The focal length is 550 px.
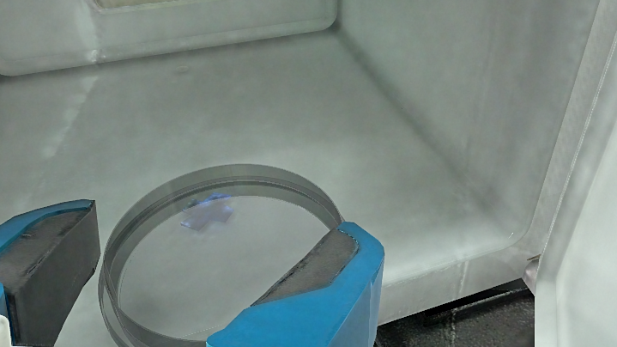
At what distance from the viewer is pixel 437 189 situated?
30.2 centimetres

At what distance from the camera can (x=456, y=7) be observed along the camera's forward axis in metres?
0.282

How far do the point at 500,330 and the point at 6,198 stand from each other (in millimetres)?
275

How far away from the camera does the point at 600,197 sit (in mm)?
180

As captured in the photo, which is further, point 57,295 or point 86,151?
point 86,151

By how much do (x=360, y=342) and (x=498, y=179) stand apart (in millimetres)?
172

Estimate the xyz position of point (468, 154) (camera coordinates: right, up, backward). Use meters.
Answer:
(0.091, 0.011, -0.303)

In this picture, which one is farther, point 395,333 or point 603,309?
point 395,333

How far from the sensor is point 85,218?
0.191 m

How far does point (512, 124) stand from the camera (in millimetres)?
257

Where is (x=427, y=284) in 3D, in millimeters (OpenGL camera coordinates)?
(59, -55, -266)

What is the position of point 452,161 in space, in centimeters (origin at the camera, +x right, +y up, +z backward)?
(8.6, 0.7, -31.7)

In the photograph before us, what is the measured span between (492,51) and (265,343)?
7.92 inches

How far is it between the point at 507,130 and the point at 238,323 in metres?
0.190

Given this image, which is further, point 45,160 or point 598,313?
point 45,160

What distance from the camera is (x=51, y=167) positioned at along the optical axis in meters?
0.327

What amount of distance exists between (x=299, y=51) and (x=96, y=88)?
0.151m

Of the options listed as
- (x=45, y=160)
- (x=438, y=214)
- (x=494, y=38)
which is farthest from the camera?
(x=45, y=160)

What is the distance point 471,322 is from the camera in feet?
0.972

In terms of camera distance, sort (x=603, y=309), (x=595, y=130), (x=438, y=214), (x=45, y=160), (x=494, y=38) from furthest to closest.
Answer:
(x=45, y=160) → (x=438, y=214) → (x=494, y=38) → (x=595, y=130) → (x=603, y=309)

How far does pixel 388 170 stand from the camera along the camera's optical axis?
0.316 m

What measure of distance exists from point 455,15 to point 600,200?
14.3 centimetres

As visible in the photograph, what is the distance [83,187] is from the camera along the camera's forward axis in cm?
31.1
